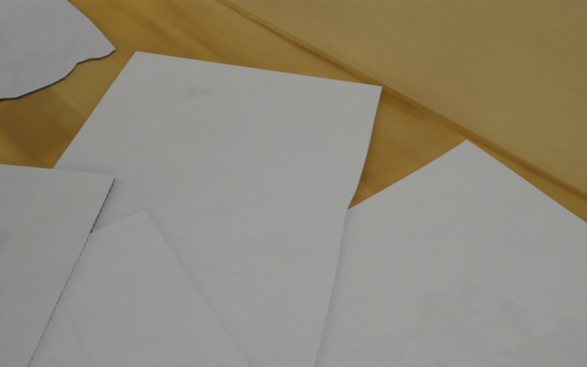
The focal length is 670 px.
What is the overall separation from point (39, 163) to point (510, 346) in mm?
333

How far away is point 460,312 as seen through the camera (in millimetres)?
382

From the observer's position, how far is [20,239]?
413 millimetres

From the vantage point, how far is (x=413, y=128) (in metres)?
0.500

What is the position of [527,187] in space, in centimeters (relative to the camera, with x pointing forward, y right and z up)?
(45.4, 15.9, -0.3)

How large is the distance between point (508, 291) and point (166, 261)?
205 millimetres

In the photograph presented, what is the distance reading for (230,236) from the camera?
0.420 metres

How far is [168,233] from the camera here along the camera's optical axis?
421 millimetres

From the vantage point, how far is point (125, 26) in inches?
23.43

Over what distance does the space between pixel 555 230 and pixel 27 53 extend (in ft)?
1.431

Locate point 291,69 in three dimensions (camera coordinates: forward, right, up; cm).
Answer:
(55.2, -0.2, 9.5)

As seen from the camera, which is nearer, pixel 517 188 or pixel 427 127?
pixel 517 188

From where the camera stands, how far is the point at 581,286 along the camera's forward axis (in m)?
0.395

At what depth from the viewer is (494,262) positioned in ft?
1.338

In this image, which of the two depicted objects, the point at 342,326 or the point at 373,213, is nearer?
the point at 342,326

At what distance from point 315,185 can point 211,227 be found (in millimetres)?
77

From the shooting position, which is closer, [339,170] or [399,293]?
[399,293]
